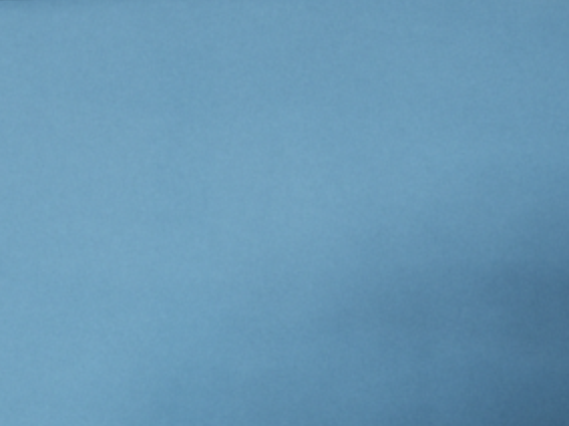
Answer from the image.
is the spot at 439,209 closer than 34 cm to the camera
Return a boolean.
true
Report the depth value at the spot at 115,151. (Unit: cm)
19.6
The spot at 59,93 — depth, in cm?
19.9
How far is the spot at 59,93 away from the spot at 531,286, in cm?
6.9
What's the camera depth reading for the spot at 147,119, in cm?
19.8
